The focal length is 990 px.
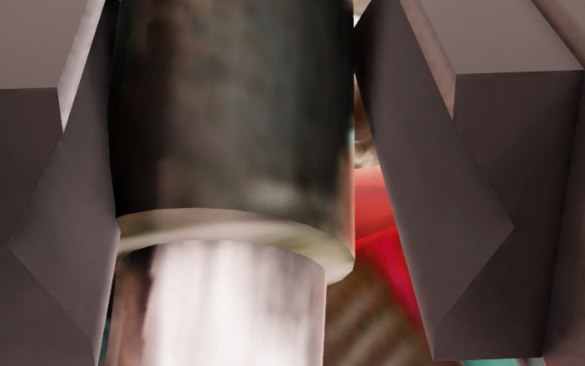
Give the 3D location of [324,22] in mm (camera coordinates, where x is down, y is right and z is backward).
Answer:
(-15, 3, -92)

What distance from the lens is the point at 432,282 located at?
0.070 metres

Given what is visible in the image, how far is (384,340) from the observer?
0.148 meters

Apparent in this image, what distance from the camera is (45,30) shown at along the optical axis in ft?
0.211

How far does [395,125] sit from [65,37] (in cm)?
3.5

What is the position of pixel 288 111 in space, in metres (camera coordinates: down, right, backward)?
(-0.006, 0.000, -0.085)

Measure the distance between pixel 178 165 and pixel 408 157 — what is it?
0.019 m

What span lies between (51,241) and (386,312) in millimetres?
91

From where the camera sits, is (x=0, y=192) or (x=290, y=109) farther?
(x=290, y=109)

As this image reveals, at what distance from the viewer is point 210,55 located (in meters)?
0.084

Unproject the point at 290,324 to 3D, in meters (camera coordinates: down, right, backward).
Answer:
(0.012, 0.000, -0.085)

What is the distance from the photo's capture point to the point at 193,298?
0.272 ft

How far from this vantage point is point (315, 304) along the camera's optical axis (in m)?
0.089

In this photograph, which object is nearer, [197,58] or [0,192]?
[0,192]

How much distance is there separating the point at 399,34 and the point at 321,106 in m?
0.015

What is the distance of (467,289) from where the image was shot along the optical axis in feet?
0.215

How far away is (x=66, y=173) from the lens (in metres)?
0.075

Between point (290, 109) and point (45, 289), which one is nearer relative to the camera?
point (45, 289)

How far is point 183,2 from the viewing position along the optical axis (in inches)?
3.44
